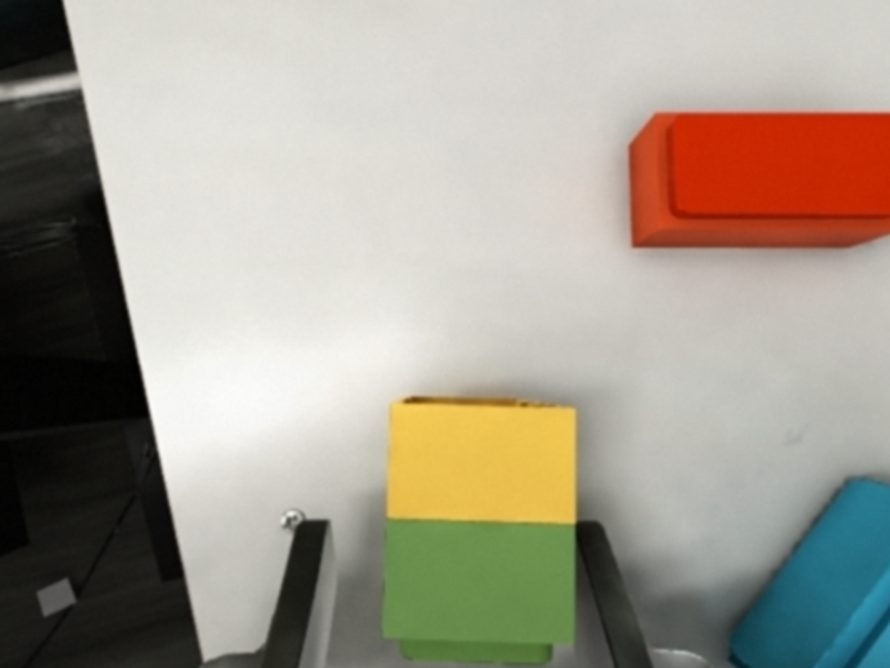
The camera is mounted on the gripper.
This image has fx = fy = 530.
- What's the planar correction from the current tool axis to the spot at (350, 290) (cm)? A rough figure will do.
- 3 cm left / 3 cm up.
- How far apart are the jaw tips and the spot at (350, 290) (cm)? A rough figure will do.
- 7 cm.
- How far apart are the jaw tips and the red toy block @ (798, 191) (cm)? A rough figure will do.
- 12 cm.
